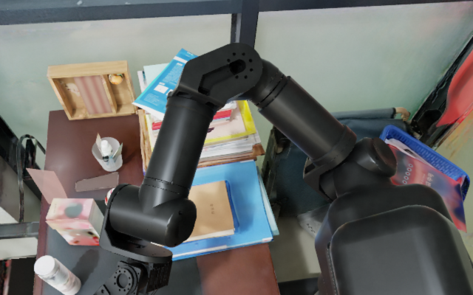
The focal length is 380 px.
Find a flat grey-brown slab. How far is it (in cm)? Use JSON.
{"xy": [104, 184], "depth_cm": 108.6}
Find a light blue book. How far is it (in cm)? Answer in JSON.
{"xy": [155, 70], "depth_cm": 99.4}
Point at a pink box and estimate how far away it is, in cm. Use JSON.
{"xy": [83, 212], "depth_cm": 85.7}
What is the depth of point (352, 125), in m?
1.437
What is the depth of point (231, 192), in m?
1.082
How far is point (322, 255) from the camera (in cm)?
71.4
